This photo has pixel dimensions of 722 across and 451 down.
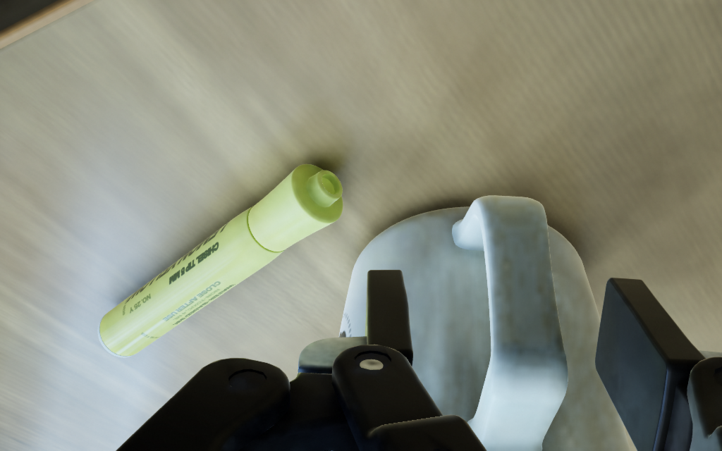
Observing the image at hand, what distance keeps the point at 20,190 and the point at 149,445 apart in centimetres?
17.1

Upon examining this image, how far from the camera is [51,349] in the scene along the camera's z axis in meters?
0.328

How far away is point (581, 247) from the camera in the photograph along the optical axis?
0.847 ft

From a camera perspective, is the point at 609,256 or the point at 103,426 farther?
the point at 103,426

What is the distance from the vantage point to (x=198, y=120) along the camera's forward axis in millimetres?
220

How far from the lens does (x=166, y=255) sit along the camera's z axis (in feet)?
0.892

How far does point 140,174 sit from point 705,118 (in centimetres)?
15.8

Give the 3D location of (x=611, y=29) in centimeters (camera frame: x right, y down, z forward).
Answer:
(5.9, -4.6, 19.0)

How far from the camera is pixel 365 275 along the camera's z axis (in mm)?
240

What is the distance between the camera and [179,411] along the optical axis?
0.108 metres

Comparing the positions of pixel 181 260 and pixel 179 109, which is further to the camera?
pixel 181 260

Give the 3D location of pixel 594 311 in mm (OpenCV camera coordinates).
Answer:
(67, 25, 233)

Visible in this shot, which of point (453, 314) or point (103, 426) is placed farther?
point (103, 426)

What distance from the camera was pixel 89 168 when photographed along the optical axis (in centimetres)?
23.8

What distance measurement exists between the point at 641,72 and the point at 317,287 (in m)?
0.133

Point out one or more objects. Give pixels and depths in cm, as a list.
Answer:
- yellow marker (239, 249): 23.8 cm

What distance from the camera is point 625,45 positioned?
19.4 cm

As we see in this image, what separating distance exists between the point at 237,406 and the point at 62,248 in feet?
0.599
